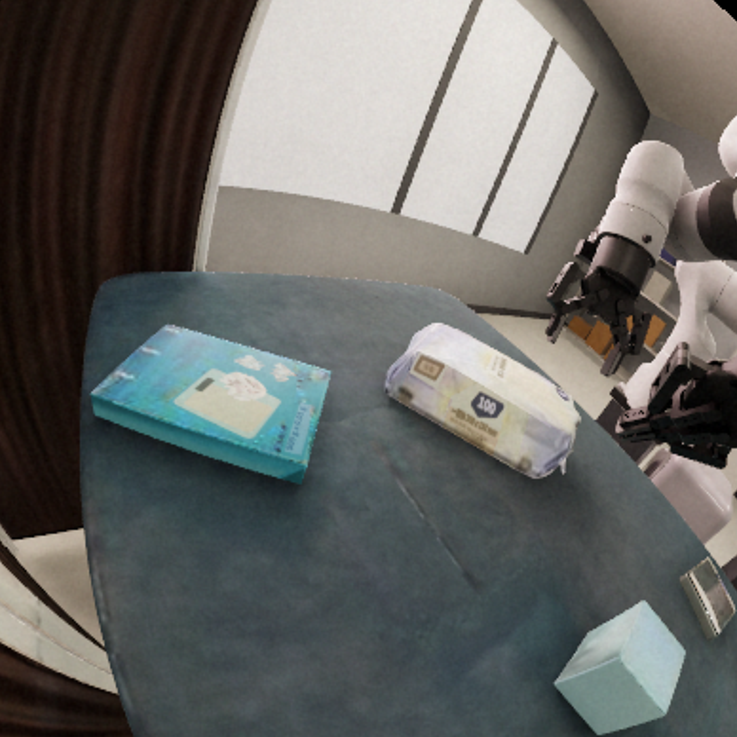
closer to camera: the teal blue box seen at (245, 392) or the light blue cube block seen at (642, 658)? In the comparison between the teal blue box seen at (245, 392) and the light blue cube block seen at (642, 658), the closer to the camera is the light blue cube block.
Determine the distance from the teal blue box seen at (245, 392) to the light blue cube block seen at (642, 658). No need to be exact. The 3D distance between the teal blue box seen at (245, 392) and the light blue cube block seen at (642, 658) comes to 0.38 m.
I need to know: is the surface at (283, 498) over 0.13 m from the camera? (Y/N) Y
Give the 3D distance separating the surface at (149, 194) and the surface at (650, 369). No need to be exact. From the surface at (149, 194) to the surface at (650, 369) it is 0.98 m.
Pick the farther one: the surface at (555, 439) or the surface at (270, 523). Depth comparison of the surface at (555, 439) and the surface at (270, 523): the farther is the surface at (555, 439).
